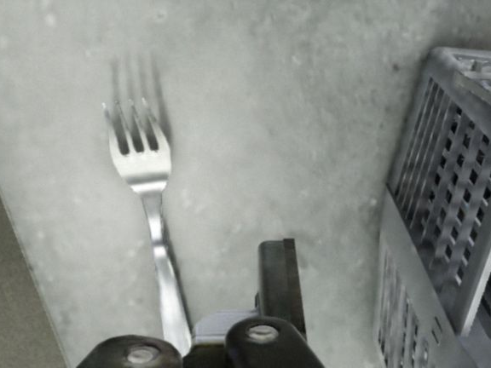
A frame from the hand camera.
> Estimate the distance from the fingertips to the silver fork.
17.7 cm.
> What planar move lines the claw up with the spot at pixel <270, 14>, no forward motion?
Left 2.1 cm, up 3.5 cm.
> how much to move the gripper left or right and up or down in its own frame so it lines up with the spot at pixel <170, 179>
Left 6.4 cm, down 3.5 cm.
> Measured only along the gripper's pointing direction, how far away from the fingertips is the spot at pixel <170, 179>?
16.7 cm.
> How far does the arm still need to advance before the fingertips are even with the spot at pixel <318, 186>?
17.1 cm.
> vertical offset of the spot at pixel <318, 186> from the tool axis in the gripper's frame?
Down 4.0 cm.
